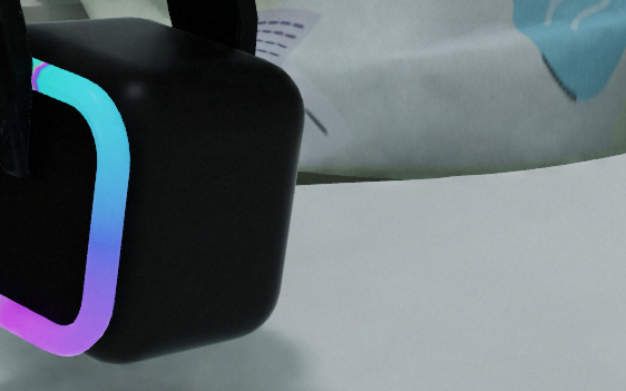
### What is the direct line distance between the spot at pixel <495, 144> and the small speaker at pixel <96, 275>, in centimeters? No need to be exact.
34 cm

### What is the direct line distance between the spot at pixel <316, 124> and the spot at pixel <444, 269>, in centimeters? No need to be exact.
13 cm

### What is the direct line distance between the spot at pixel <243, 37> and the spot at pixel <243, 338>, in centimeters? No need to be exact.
11 cm

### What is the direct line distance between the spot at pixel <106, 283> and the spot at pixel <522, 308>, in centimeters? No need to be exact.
21 cm

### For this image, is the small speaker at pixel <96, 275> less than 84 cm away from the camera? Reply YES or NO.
YES

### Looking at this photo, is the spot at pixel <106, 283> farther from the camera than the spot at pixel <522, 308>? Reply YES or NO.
NO

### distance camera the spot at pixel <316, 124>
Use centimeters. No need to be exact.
75 cm

